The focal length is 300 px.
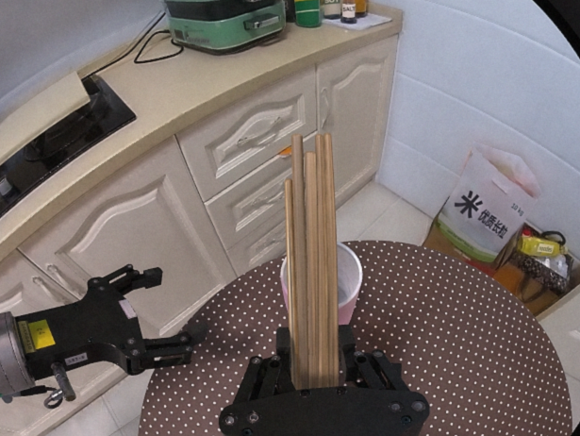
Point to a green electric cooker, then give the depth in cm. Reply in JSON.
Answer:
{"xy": [199, 8], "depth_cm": 61.7}

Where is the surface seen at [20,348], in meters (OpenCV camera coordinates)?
(-0.175, 0.087, 0.130)

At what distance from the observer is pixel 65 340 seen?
162mm

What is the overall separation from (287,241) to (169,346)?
0.13 m

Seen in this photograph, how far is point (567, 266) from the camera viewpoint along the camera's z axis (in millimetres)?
777

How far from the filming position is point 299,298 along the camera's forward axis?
16.8 cm

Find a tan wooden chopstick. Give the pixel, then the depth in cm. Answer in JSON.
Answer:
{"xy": [324, 349], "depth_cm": 16.9}

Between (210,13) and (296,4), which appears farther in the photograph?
(296,4)

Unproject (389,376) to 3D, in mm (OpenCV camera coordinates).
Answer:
(48, 78, 130)

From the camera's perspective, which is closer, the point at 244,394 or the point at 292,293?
the point at 244,394

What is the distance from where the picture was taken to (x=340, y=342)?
6.29 inches

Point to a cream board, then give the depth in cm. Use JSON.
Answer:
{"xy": [26, 130], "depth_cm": 46.7}

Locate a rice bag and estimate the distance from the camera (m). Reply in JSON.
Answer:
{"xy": [474, 206], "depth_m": 0.876}

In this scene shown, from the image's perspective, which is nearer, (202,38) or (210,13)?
(210,13)

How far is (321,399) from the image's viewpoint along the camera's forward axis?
0.12m

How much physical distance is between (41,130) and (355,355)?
0.67 m

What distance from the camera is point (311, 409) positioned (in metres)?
0.11

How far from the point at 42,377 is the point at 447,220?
116.5cm

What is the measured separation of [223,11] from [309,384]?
2.512 ft

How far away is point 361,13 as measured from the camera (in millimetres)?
871

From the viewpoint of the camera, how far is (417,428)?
3.93 inches
